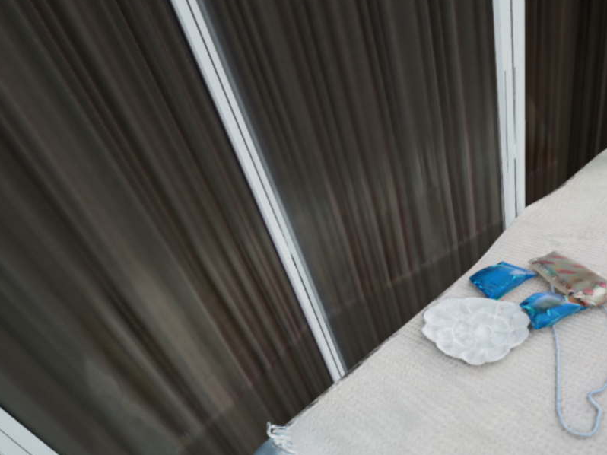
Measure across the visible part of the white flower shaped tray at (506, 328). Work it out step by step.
Actual size ≈ 17.4 cm
Opposite edges: (422, 328), (528, 333)
Size in the image = √((528 - 422)² + (333 - 328)²) = 106 px
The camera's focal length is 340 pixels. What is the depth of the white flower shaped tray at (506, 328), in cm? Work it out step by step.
Distance from the camera = focal length × actual size / size in the image = 340 × 17.4 / 106 = 55.8 cm
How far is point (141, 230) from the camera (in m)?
0.58
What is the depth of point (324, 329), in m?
1.01
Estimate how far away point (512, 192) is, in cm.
89.1
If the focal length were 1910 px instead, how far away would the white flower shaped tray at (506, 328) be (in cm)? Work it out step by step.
Distance from the camera = focal length × actual size / size in the image = 1910 × 17.4 / 106 = 313.5 cm
